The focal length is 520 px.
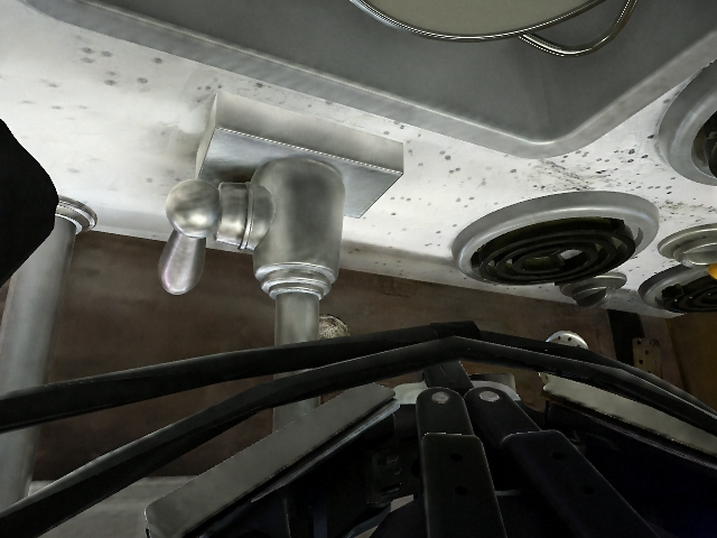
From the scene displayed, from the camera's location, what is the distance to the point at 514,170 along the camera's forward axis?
28.1 cm

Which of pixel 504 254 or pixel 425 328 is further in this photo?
pixel 504 254

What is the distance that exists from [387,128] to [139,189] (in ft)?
0.469

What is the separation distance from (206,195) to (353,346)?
0.557ft

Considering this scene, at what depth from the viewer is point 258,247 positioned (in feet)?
0.736

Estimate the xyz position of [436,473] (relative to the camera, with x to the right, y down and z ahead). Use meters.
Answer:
(0.014, 0.036, 0.092)

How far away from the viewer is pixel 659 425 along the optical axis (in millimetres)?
108

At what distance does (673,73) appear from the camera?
212mm

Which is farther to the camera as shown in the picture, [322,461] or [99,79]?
[99,79]

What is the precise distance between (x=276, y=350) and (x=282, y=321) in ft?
0.524

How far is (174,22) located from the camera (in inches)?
7.21

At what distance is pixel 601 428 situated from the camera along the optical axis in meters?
0.114

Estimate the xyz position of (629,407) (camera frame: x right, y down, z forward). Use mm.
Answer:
(60, 31, 115)

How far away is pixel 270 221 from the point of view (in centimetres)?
22.1

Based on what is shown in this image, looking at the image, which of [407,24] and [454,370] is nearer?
[454,370]

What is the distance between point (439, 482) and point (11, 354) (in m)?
0.255

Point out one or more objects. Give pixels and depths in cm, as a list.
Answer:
- tap lever [199, 204]: 21.4 cm
- hob knob [598, 293]: 43.8 cm

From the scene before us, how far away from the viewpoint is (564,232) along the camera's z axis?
1.034 feet
